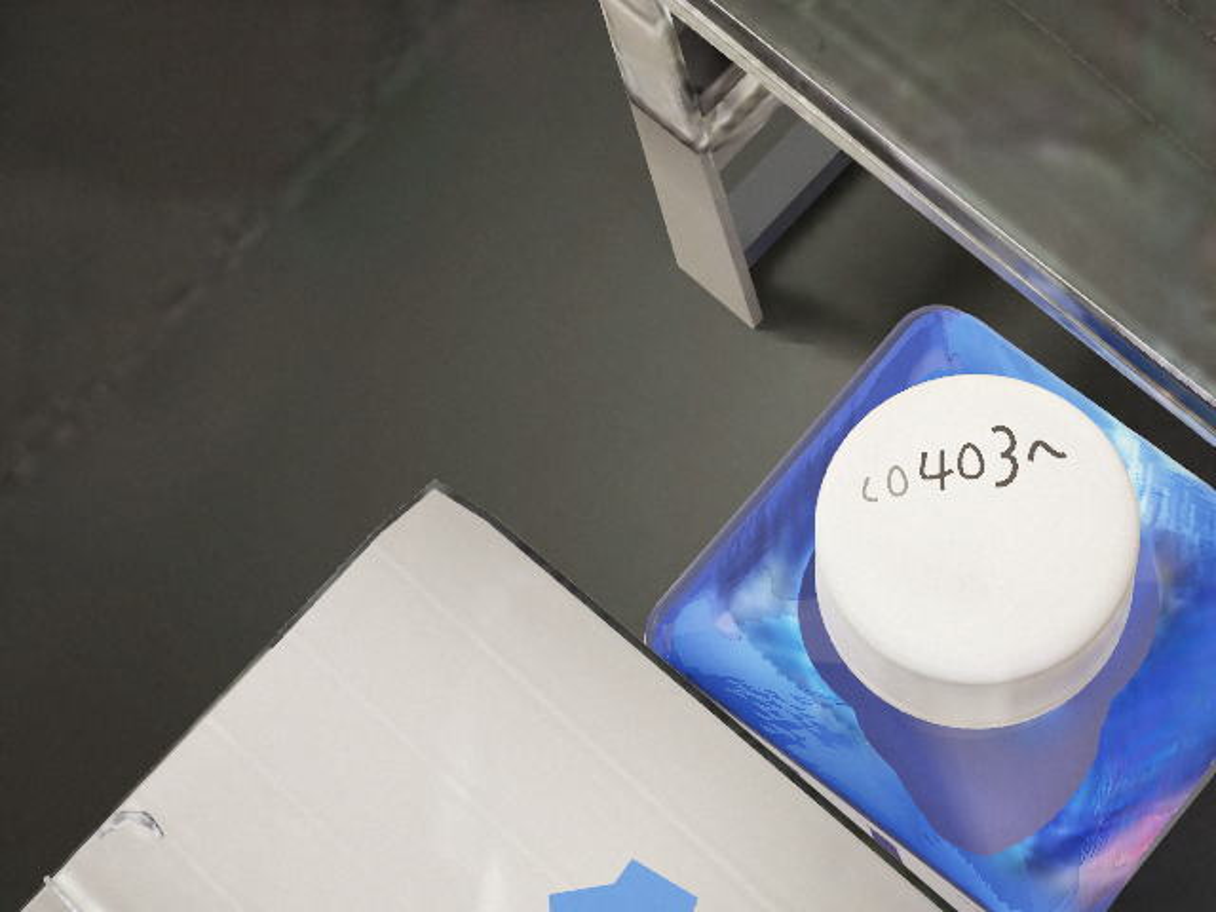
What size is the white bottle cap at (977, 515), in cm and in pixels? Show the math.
Real size ≈ 4.4 cm
Edge pixels: (977, 374), (977, 727)
Size in the image = 727 - 374 = 353 px
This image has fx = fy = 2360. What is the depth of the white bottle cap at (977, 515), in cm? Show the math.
Distance = focal length × real size / size in the image = 2360 × 4.4 / 353 = 29.4 cm
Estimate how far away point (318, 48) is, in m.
0.523
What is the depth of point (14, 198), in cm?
52.3
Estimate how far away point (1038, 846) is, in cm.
30.9
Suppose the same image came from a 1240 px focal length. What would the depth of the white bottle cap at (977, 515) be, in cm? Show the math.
Distance = focal length × real size / size in the image = 1240 × 4.4 / 353 = 15.5 cm
